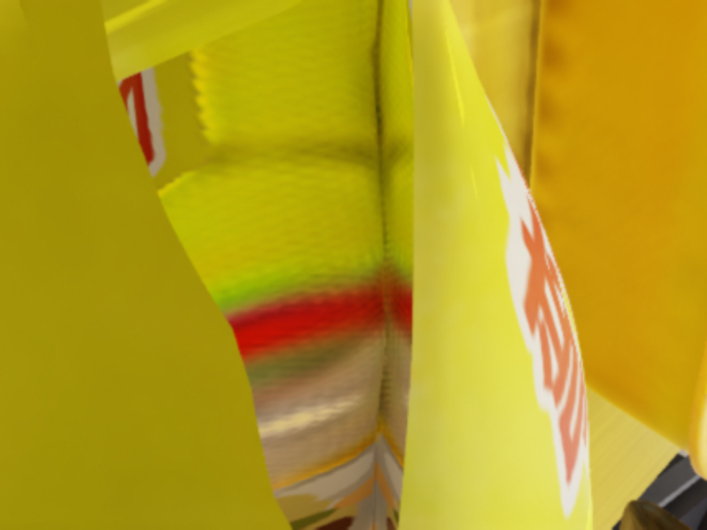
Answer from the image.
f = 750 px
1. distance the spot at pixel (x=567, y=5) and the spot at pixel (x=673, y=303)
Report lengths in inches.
about 2.9 inches
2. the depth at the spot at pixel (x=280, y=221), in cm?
about 12.8 centimetres
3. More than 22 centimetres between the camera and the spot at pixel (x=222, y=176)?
no
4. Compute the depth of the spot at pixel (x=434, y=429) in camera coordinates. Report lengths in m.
about 0.022 metres
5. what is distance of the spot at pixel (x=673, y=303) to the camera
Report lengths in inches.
about 6.8 inches
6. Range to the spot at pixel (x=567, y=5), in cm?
about 17.3 centimetres
